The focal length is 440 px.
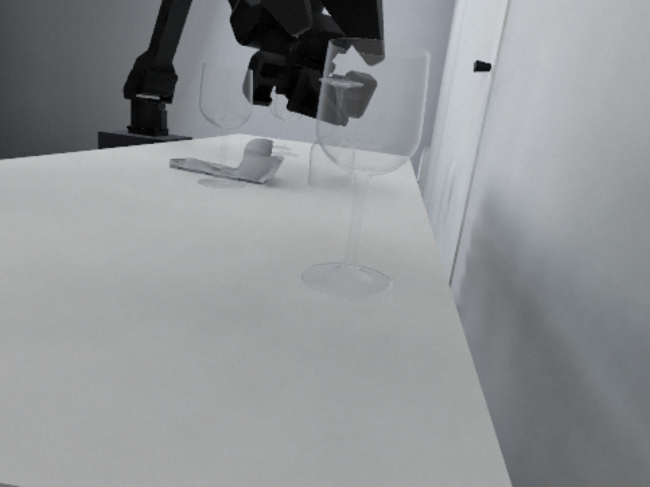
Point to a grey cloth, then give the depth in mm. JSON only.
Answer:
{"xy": [259, 154], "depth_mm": 559}

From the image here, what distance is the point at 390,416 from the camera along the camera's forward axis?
5.88 inches

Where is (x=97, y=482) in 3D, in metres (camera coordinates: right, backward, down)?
(-0.057, -0.115, 0.060)

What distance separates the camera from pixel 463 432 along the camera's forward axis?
145mm

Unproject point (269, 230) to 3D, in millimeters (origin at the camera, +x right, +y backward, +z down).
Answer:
(-42, -348, -11)

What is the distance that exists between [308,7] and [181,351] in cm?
15.4

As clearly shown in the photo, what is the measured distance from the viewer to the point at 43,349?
0.546 ft

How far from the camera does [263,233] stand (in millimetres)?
339

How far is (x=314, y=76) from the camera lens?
54.2 centimetres

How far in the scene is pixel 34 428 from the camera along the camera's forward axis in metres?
0.130

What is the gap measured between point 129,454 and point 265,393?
45 millimetres

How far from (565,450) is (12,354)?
533mm

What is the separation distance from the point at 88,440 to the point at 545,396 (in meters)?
0.569

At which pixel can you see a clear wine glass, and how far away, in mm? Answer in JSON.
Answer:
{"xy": [359, 119], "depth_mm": 208}

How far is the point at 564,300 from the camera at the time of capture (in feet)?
1.762

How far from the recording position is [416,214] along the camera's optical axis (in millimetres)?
471

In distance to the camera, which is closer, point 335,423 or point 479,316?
point 335,423

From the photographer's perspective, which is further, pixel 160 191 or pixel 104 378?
pixel 160 191
